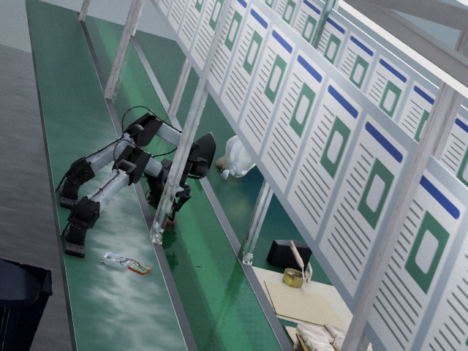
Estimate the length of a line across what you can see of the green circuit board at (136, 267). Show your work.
Physical size ≈ 6.4 cm
Endpoints: (130, 264), (147, 272)
Size in the image = √((147 − 130)² + (272 − 264)²) = 19 px
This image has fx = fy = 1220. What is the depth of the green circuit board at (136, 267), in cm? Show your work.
Depth = focal length × physical size / size in the image = 1220 × 6.4 / 19 = 410.9 cm
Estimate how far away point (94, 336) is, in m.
3.526
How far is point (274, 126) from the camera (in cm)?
341.6
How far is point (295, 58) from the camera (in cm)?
338.9
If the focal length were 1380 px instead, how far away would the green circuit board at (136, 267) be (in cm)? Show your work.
Depth = focal length × physical size / size in the image = 1380 × 6.4 / 19 = 464.8 cm
